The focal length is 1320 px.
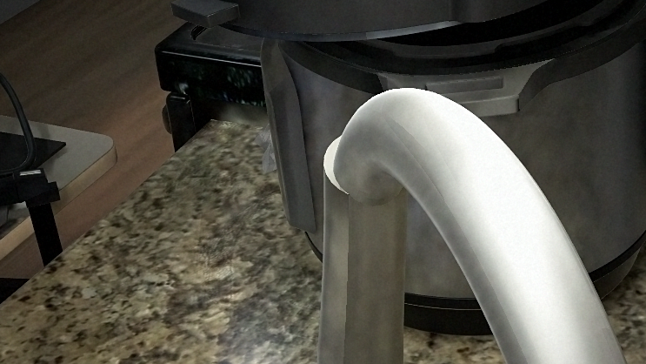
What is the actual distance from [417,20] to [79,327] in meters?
0.352

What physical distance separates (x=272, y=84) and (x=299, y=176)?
0.202 feet

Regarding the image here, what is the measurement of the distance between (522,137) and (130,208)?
0.381m

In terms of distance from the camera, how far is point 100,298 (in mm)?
901

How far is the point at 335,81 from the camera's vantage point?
2.437 ft

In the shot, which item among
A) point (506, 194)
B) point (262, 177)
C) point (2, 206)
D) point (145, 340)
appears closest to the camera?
point (506, 194)

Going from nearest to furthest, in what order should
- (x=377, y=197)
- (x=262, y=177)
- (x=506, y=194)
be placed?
(x=506, y=194) < (x=377, y=197) < (x=262, y=177)

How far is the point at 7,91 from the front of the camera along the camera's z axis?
1228 millimetres

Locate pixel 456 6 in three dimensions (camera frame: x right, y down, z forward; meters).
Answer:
(0.066, -0.086, 0.648)

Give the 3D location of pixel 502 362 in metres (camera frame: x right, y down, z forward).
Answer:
(0.108, 0.109, 0.793)

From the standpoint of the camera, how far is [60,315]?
2.913 ft

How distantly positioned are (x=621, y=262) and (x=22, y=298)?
1.333 ft

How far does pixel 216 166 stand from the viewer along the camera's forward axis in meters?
1.047

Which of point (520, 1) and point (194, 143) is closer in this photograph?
point (520, 1)

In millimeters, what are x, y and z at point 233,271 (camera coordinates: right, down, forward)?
(-62, 62, 912)

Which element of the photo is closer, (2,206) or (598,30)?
(598,30)

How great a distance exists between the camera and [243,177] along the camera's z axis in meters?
1.027

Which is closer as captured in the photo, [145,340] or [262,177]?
[145,340]

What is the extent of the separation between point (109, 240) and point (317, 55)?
29.0 centimetres

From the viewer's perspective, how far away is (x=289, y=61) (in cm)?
78.4

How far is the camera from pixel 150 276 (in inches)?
36.13

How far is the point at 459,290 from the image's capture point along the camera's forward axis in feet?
2.549

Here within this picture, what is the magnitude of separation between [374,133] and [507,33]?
0.611 metres
